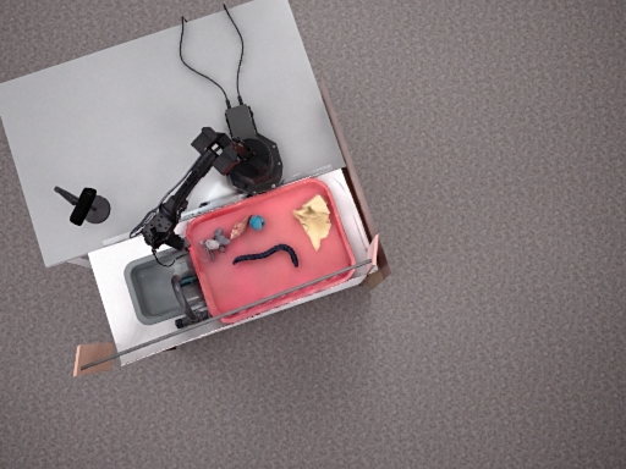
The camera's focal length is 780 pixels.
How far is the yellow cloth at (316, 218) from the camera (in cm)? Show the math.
True size ≈ 10.8 cm
Edge pixels: (306, 202), (327, 235)
Size in pixels = √((327 - 306)² + (235 - 202)²) = 39 px
Distance = focal length × true size / size in pixels = 780 × 10.8 / 39 = 216.0 cm
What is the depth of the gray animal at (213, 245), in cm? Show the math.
True size ≈ 6.3 cm
Edge pixels: (206, 250), (226, 237)
Size in pixels = √((226 - 206)² + (250 - 237)²) = 24 px
Distance = focal length × true size / size in pixels = 780 × 6.3 / 24 = 204.8 cm
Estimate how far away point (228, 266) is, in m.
2.10
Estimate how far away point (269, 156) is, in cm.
204.4
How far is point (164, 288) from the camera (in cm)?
216.6
